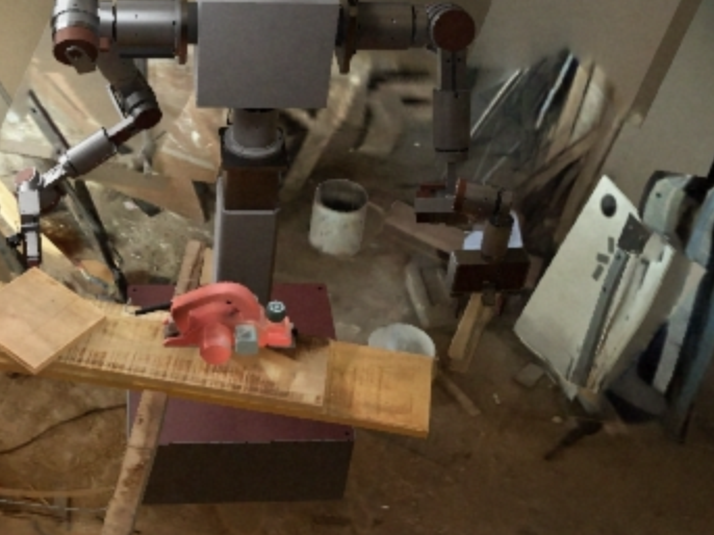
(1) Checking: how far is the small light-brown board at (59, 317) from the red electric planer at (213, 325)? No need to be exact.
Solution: About 0.3 meters.
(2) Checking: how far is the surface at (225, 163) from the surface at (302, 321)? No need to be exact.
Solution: About 0.8 meters.
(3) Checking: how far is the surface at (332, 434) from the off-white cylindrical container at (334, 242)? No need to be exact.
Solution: About 1.0 meters.
